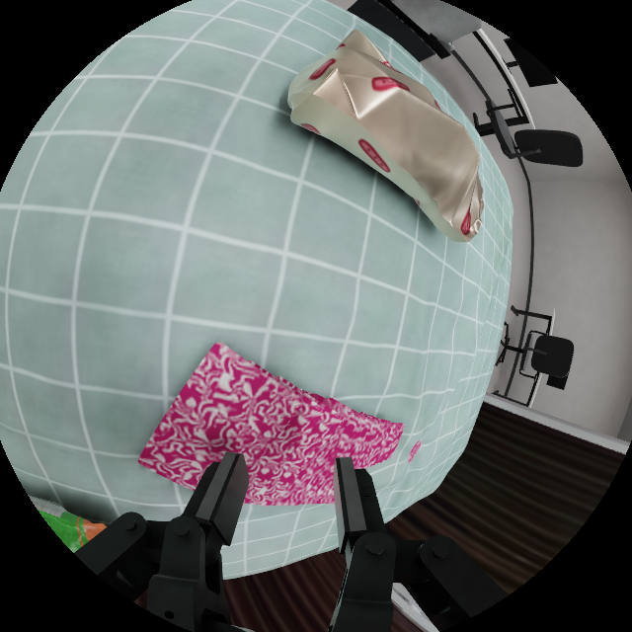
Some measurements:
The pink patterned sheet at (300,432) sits 12.2cm from the camera.
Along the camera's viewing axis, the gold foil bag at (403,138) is 8.4cm out.
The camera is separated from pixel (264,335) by 11.2cm.
